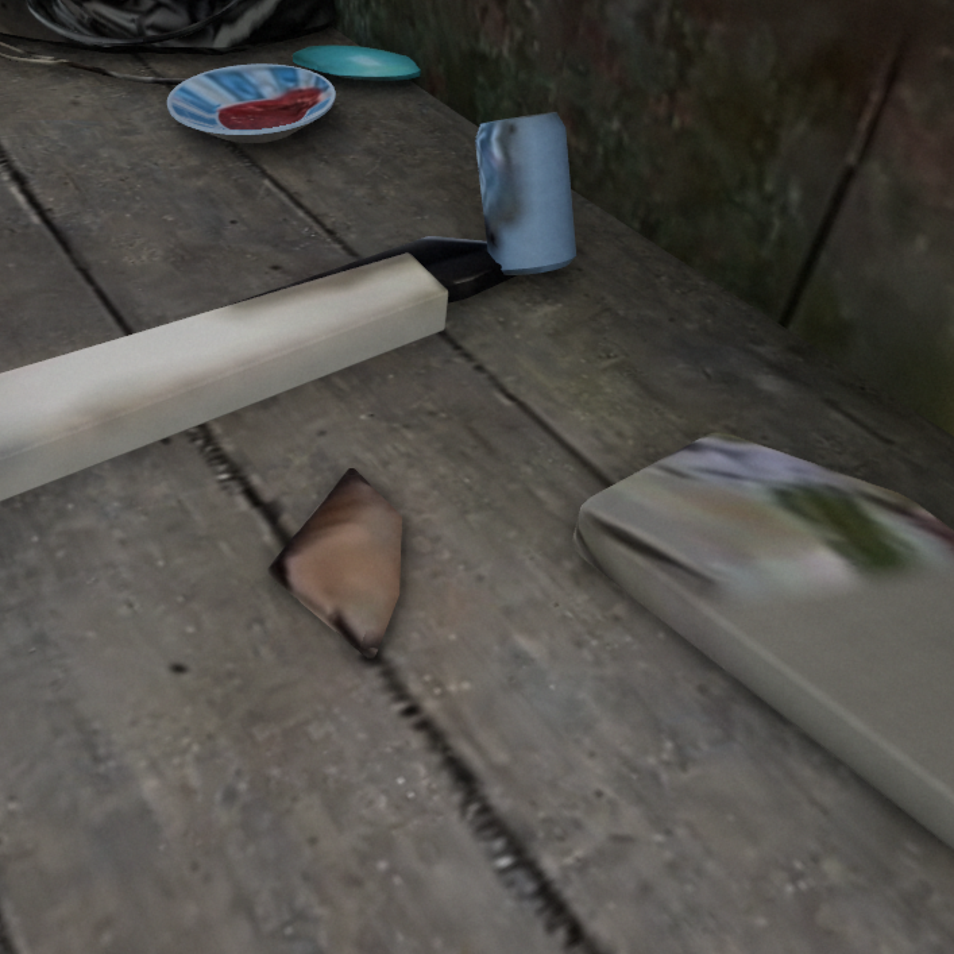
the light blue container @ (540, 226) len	7.9 cm.
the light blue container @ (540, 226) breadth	4.7 cm.
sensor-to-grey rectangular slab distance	34.2 cm.
